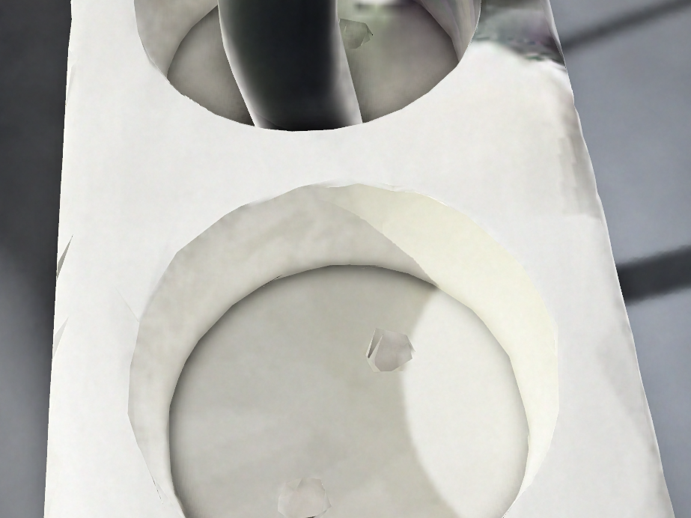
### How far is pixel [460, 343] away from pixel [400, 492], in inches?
Going straight from pixel [460, 343] to pixel [400, 492] covers 0.7 in.

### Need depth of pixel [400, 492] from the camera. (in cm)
The distance from the camera to pixel [400, 492] is 10.0 cm.

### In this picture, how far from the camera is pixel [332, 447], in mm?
Along the camera's viewing axis, pixel [332, 447] is 103 mm out.

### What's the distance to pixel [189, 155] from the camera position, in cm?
From the viewpoint of this photo, pixel [189, 155] is 10.0 cm away.

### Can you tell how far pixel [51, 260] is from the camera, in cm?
Pixel [51, 260] appears at a camera distance of 13.7 cm.

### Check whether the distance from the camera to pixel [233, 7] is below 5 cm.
No.

